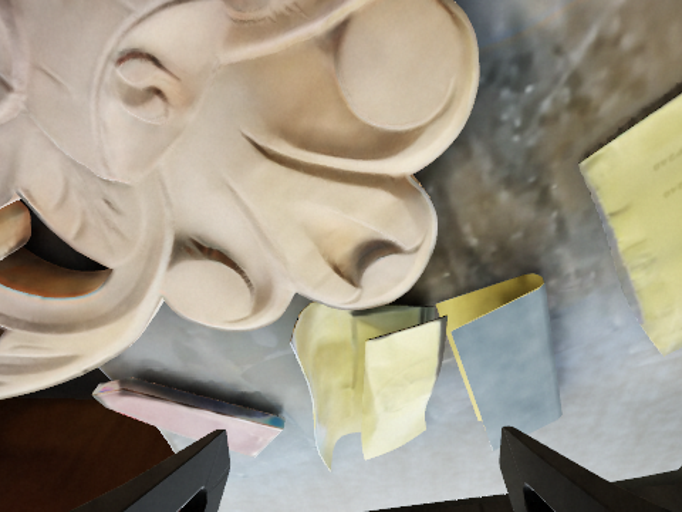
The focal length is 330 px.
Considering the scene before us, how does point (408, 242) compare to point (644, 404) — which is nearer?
point (408, 242)

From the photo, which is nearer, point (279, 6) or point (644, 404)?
point (279, 6)

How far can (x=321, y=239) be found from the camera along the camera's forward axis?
0.124 meters

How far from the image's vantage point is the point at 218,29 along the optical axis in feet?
0.300

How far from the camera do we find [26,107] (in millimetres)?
104

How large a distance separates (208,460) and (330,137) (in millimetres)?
97

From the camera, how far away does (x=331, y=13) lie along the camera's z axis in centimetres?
8.7

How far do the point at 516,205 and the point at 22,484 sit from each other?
111.0cm

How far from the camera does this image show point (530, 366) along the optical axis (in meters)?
0.173

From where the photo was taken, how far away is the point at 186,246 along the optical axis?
0.421 ft

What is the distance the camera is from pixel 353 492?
277mm

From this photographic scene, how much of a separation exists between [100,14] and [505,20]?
117mm

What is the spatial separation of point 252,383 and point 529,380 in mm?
159

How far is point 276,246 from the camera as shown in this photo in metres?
0.125

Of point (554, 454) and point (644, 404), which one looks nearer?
point (554, 454)

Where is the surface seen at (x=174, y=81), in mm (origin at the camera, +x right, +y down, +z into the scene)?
(-47, -49, 98)

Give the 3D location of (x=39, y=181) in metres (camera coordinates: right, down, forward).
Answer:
(-0.098, -0.024, 0.115)
